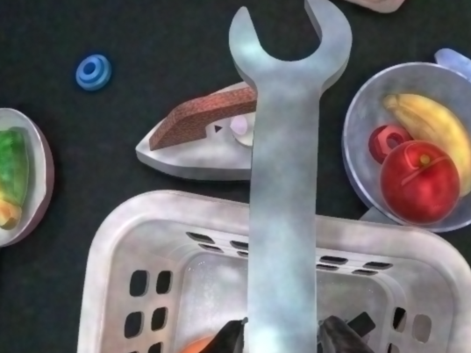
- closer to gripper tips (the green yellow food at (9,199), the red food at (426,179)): the red food
